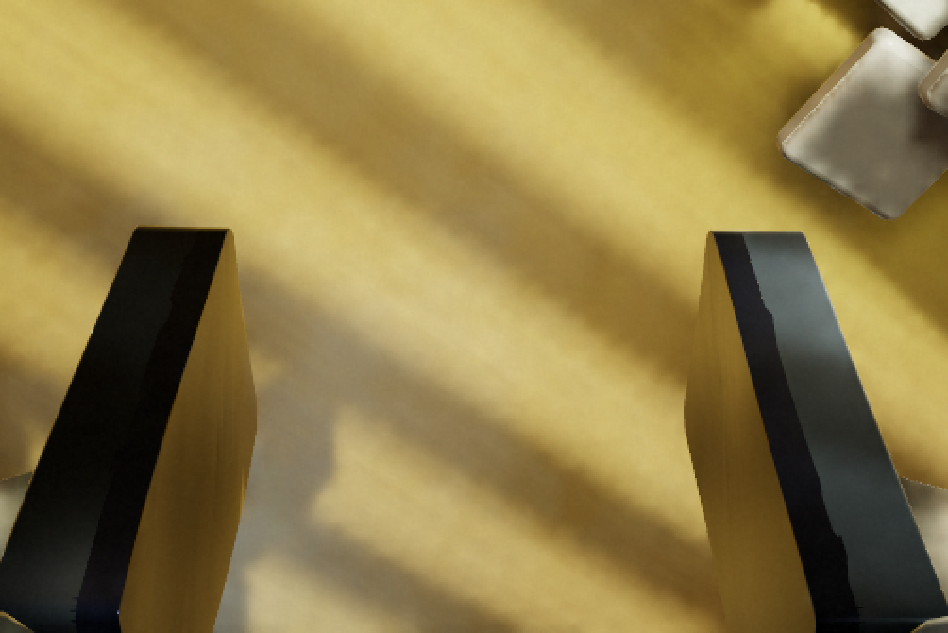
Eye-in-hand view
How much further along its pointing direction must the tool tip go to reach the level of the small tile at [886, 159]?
Roughly 4 centimeters
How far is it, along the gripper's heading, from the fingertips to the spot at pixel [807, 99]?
Roughly 5 centimeters
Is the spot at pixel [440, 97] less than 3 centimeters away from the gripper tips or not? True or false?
False
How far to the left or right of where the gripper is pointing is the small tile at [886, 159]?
Right: 5 centimeters
